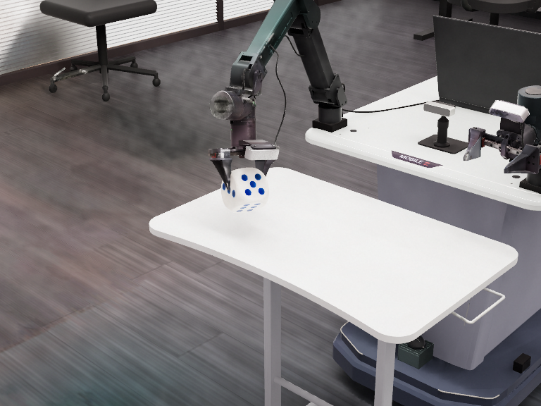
The white die at x=247, y=186 is how far from the camera in metres? Round it. -> 1.9
What's the straight distance from pixel x=227, y=387 over to the white die at x=247, y=186 in metres? Round it. -> 0.9
Checking: how far is pixel x=473, y=336 from my camera right now in metres? Round it. -> 2.4
